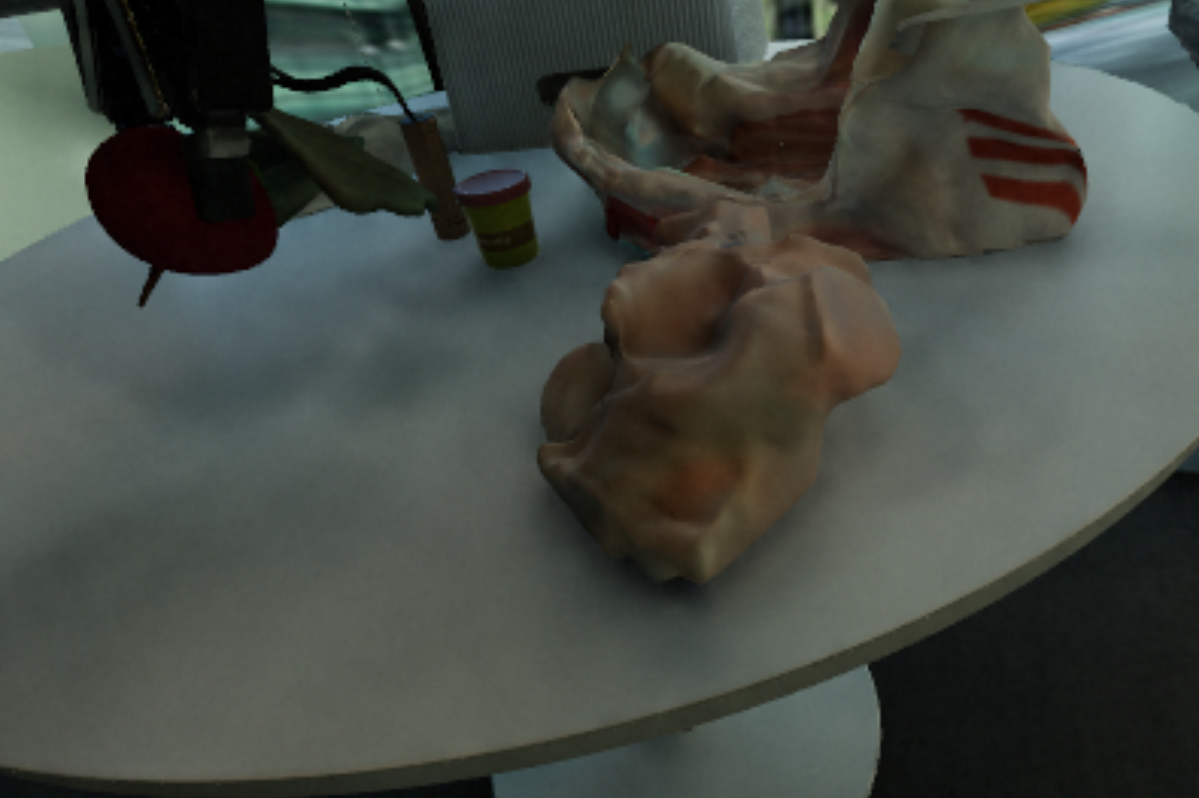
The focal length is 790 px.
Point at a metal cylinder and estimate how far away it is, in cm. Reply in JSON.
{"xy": [429, 147], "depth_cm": 55.3}
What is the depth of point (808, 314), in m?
0.278
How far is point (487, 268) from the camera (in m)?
0.540
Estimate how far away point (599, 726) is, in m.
0.240
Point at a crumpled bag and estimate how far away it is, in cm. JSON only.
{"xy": [678, 441], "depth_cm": 27.3}
